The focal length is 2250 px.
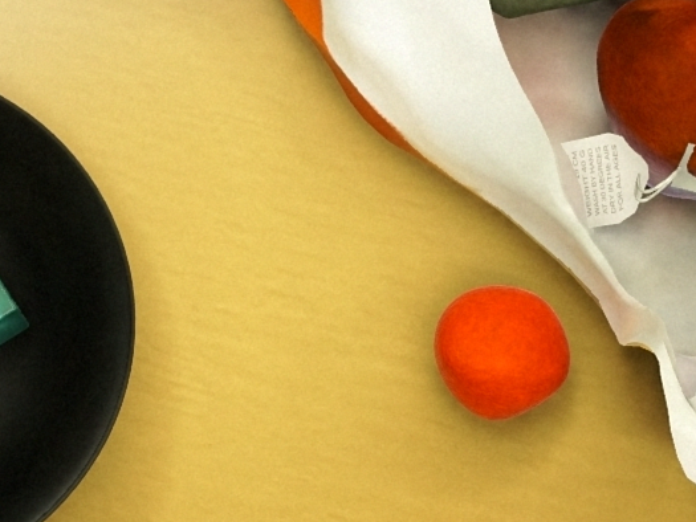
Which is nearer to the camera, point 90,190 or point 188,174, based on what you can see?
point 90,190

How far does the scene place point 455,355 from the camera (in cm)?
73.6

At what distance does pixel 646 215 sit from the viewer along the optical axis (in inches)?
31.04

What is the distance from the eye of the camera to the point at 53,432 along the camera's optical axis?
0.721m

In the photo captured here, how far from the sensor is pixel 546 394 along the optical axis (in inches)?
29.42

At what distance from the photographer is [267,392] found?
0.761m

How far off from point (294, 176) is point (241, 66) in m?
0.045

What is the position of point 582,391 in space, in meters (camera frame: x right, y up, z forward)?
(0.082, -0.045, 0.781)

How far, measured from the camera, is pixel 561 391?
78.0 centimetres

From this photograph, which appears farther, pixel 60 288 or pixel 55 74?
pixel 55 74

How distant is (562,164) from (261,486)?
0.157m

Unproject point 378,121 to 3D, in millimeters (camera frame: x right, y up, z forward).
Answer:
(11, 49, 791)

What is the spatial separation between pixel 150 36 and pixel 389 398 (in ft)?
0.506

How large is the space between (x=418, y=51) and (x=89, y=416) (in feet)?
0.561

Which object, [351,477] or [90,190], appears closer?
[90,190]

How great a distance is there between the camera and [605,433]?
30.62 inches

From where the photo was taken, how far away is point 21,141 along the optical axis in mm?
719

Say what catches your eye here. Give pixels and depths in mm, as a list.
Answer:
- plush toy (654, 58): 752 mm
- red round toy (499, 370): 736 mm
